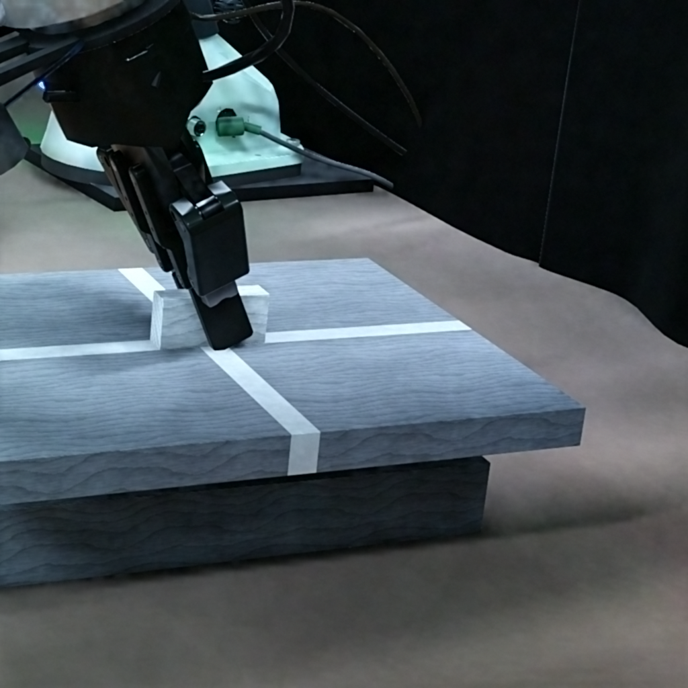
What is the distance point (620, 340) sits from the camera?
48.16 inches

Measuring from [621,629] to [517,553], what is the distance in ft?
0.27

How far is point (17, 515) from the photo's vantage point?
787 millimetres

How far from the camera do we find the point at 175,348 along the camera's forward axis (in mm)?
862

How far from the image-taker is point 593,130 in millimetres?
1314

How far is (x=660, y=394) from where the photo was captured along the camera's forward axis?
112.9 centimetres

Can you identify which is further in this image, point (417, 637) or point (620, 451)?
point (620, 451)

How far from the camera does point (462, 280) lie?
1.32 m

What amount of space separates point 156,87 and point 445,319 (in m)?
0.24

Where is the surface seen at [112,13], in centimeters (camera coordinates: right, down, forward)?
(-10.0, -14.3, 76.3)

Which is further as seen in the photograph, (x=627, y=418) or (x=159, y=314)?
(x=627, y=418)

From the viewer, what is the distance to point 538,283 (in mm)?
1330

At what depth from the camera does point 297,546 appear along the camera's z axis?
858mm

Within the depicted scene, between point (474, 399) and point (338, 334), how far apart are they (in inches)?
3.92

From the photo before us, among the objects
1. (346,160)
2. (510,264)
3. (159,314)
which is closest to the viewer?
(159,314)

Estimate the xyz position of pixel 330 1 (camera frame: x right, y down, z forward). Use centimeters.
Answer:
(-1.2, -30.3, 155.9)

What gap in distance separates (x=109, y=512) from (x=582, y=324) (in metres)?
0.53

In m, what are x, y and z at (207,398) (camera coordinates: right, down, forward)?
(-0.062, 0.025, 0.806)

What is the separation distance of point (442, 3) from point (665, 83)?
0.25 meters

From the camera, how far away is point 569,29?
52.11 inches

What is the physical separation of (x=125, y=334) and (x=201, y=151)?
0.11m

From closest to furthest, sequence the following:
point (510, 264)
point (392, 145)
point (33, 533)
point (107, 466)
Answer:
point (107, 466)
point (33, 533)
point (510, 264)
point (392, 145)

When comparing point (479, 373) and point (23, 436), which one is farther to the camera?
point (479, 373)
